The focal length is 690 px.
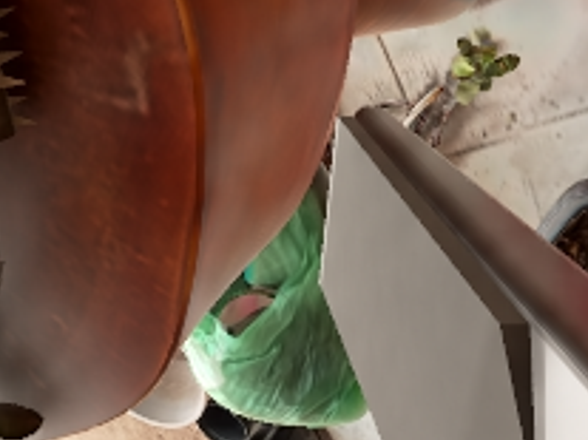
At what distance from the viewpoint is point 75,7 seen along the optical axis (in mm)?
191

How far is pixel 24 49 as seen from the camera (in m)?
0.205

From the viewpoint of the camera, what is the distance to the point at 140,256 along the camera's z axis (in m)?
0.228

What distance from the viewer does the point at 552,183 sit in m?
1.006

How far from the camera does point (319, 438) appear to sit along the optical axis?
1446 mm

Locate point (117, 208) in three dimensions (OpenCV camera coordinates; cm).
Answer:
(-6.0, -0.3, 22.1)

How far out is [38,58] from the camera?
204 mm

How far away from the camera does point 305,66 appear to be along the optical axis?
28.4cm

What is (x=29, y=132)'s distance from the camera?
22.0 cm

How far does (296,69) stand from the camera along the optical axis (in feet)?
0.907
